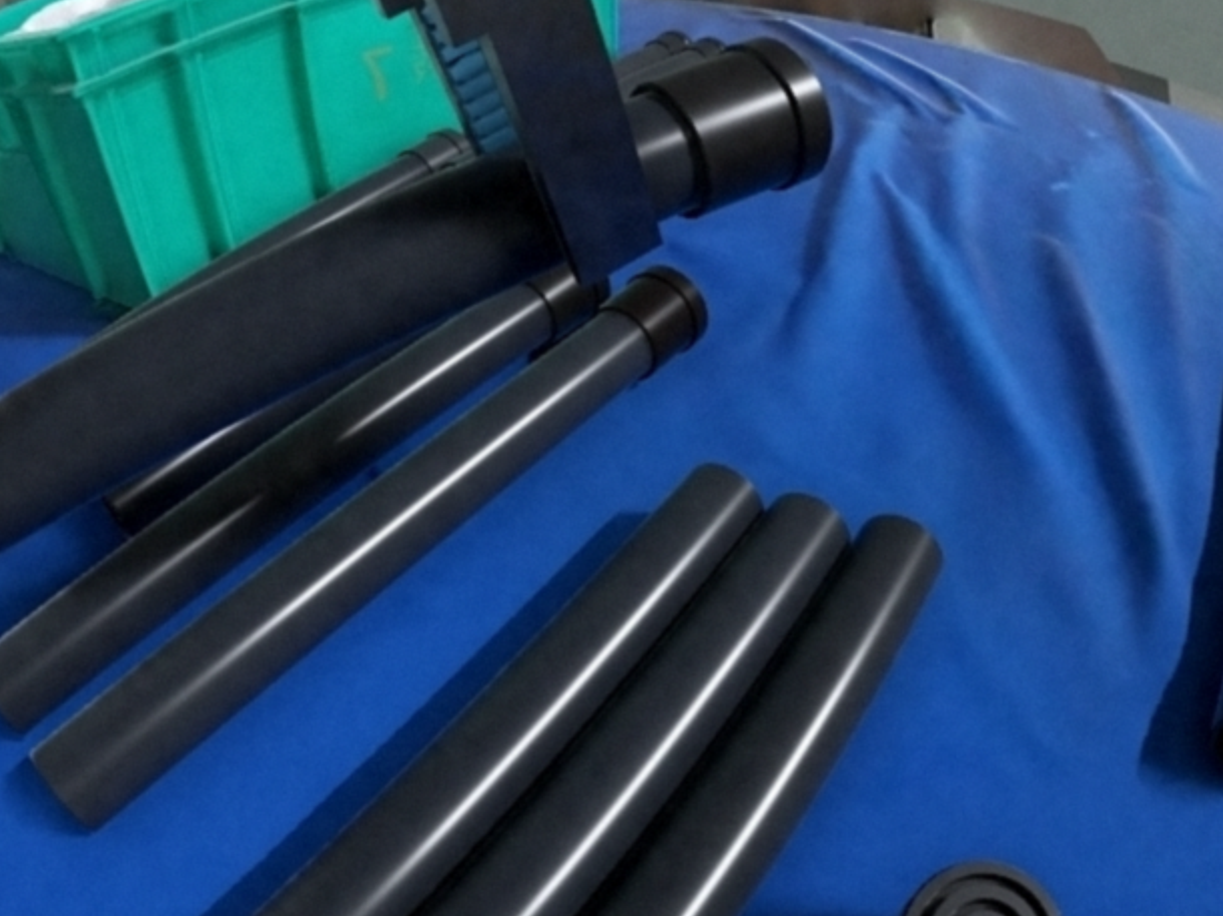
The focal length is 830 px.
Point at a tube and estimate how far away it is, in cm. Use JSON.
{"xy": [267, 345], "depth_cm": 12.8}
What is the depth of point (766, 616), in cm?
18.2
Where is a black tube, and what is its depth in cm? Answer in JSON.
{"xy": [129, 604], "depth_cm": 19.9}
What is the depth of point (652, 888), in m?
0.135
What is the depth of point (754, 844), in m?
0.142
